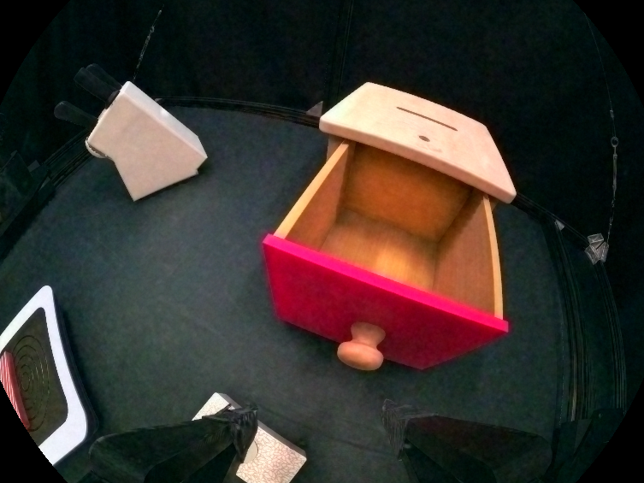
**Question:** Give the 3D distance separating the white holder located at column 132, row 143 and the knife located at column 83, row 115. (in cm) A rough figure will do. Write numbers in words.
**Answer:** seven centimetres

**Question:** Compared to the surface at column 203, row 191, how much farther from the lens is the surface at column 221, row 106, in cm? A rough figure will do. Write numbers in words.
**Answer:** fifteen centimetres

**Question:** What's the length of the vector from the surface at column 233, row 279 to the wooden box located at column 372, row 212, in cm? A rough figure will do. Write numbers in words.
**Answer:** fourteen centimetres

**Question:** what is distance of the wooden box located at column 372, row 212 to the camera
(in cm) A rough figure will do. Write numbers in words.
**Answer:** twenty-two centimetres

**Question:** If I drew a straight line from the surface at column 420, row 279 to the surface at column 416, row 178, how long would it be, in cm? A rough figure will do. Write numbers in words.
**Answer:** eight centimetres

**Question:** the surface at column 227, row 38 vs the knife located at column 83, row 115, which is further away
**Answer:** the surface at column 227, row 38

